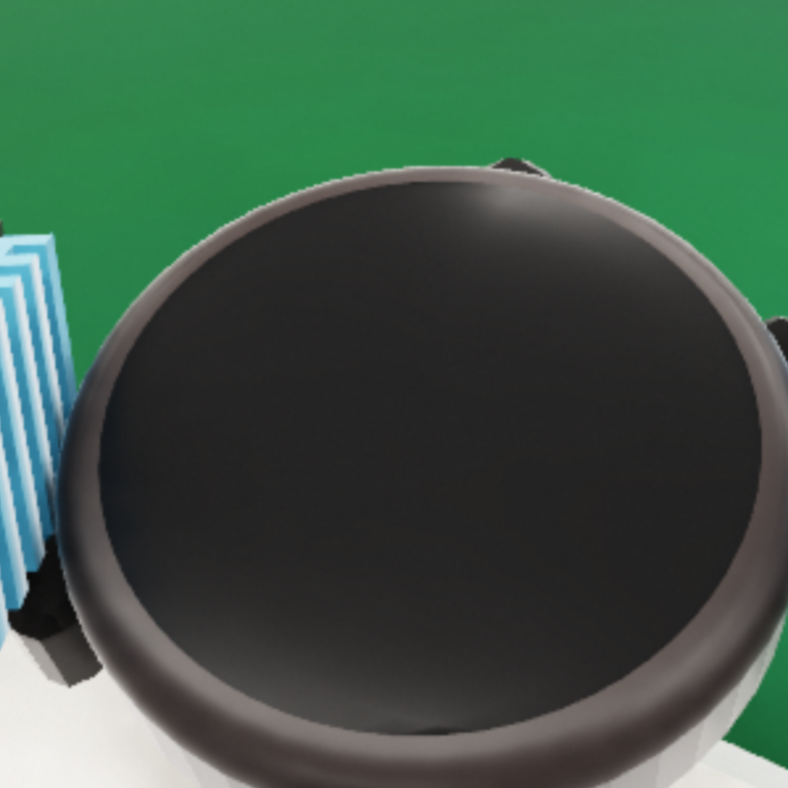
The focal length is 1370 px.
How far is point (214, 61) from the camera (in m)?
0.200
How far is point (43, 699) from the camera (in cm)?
10.2
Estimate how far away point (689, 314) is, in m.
0.083
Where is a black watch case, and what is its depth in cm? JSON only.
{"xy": [462, 612], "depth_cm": 7.2}
